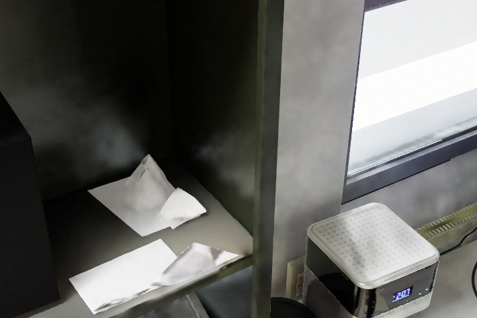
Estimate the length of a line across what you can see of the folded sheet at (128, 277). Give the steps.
Real size ≈ 19.3 cm
Opposite edges: (82, 298), (205, 245)
Size in pixels = √((205 − 82)² + (298 − 245)²) = 134 px
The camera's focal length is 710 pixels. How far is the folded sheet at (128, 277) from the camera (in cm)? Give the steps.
Distance = focal length × real size / size in pixels = 710 × 19.3 / 134 = 102.3 cm
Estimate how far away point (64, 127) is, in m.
1.14
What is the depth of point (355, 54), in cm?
139.5
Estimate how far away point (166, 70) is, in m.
1.19
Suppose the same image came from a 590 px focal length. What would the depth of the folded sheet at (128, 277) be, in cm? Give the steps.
Distance = focal length × real size / size in pixels = 590 × 19.3 / 134 = 85.0 cm
